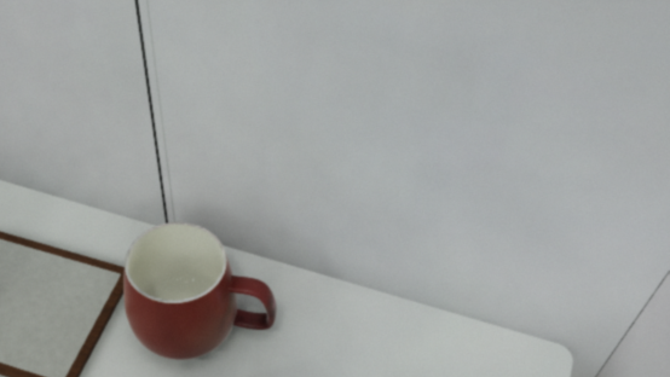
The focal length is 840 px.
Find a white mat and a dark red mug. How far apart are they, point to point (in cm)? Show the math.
White mat: at (46, 336), depth ~ 70.3 cm
Dark red mug: at (182, 283), depth ~ 73.6 cm
Difference in the image plane ~ 11.9 cm
Depth difference = 73.6 - 70.3 = 3.3 cm
Distance = sqrt(difference in the image plane**2 + depth difference**2) = sqrt(11.9**2 + 3.3**2) = 12.3 cm
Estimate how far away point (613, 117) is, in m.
0.521
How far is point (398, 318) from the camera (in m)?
0.729
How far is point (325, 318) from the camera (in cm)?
72.7
